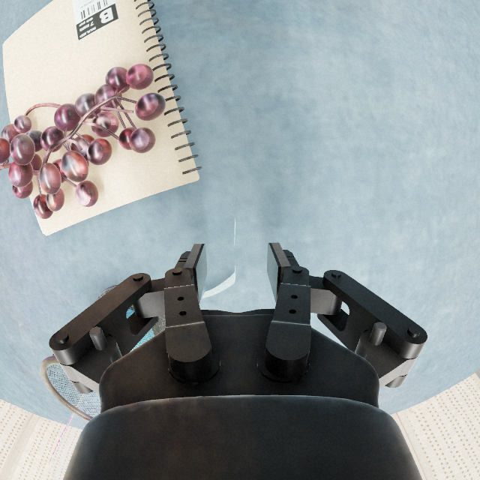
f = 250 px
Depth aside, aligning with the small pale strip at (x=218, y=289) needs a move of 14 millimeters left and 35 millimeters down.
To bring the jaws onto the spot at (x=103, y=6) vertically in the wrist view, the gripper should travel 195 millimeters up.
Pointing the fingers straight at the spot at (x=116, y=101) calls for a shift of 74 millimeters left and 104 millimeters up.
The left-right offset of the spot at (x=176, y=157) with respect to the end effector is 39 millimeters left.
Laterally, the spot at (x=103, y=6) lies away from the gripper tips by 101 millimeters left.
